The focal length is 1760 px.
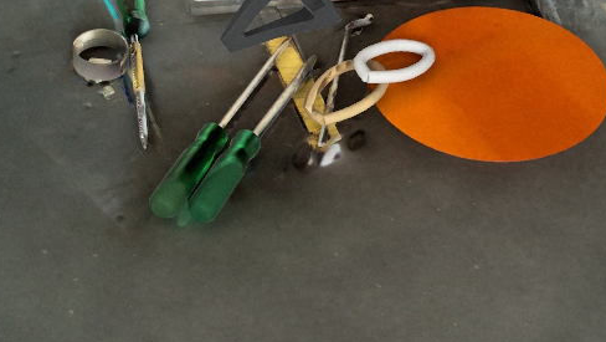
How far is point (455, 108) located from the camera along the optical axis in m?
1.43

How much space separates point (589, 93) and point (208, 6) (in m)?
0.34

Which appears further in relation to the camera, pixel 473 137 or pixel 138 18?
pixel 138 18

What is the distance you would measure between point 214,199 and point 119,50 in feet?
0.71

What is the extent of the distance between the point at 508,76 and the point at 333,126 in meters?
0.15

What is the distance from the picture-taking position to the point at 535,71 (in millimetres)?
1468

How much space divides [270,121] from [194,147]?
0.254 ft

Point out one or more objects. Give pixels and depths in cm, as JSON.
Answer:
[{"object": "tape ring", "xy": [91, 70], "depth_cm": 146.4}, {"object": "ring spanner", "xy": [370, 16], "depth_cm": 154.0}, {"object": "green long screwdriver", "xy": [173, 197], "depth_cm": 134.3}, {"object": "orange disc", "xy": [518, 106], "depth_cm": 143.3}]

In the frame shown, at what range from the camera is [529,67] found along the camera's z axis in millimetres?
1471

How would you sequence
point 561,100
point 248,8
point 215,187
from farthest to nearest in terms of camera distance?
point 561,100 → point 215,187 → point 248,8

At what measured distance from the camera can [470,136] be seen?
1.41 meters

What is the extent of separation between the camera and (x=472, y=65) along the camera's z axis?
4.816 feet

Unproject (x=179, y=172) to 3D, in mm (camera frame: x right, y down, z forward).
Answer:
(-95, 1, 1361)

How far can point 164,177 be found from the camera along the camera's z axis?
1.36m

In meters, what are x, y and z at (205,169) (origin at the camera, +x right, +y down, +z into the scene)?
(-0.076, -0.001, 1.381)

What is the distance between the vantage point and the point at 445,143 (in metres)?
1.40

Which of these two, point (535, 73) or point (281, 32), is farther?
point (535, 73)

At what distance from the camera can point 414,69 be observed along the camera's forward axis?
1.44 metres
